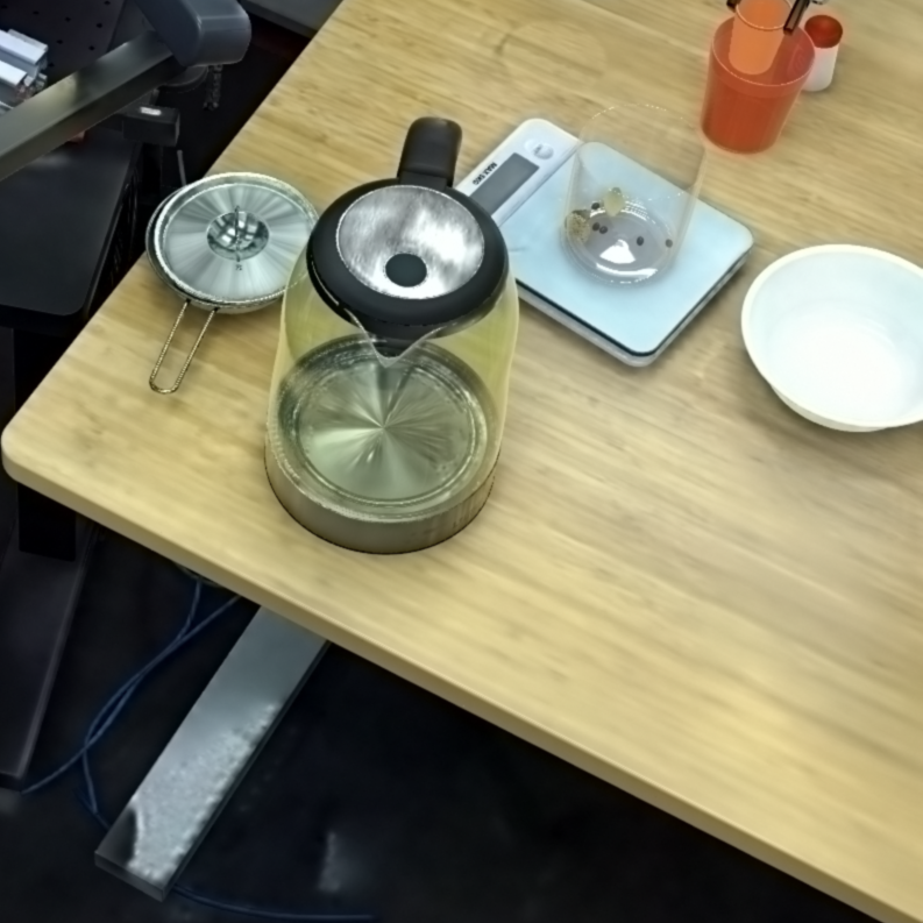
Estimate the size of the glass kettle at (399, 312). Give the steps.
Physical size: about 28.8 cm
Edge pixels: (366, 552), (428, 116)
Apparent size = sqrt((428 - 366)^2 + (552 - 116)^2) = 440 px
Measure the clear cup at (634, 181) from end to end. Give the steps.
Physical size: about 12.7 cm
Edge pixels: (609, 284), (654, 105)
Apparent size = sqrt((654 - 609)^2 + (284 - 105)^2) = 185 px
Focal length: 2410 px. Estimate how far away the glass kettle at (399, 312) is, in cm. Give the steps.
Depth = focal length * physical size / apparent size = 2410 * 28.8 / 440 = 157.7 cm
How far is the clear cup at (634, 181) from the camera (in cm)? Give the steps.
Depth = focal length * physical size / apparent size = 2410 * 12.7 / 185 = 165.4 cm
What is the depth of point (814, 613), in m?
1.576
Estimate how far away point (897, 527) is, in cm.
161.6
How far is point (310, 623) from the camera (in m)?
1.584
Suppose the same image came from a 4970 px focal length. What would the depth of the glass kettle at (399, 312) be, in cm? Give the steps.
Depth = focal length * physical size / apparent size = 4970 * 28.8 / 440 = 325.3 cm
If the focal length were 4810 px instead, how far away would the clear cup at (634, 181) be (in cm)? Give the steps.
Depth = focal length * physical size / apparent size = 4810 * 12.7 / 185 = 330.2 cm
